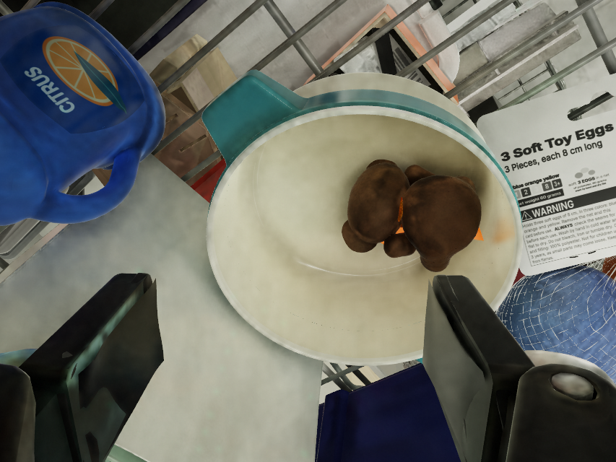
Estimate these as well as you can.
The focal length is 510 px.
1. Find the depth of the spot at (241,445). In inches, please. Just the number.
7.4
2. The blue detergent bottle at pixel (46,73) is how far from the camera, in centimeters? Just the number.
17.4
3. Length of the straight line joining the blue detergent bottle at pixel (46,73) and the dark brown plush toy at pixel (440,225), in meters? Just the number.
0.159
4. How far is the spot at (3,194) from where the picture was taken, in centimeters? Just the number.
15.6
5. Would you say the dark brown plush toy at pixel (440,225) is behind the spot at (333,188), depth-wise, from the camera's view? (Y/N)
N
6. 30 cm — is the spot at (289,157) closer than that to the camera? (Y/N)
Y
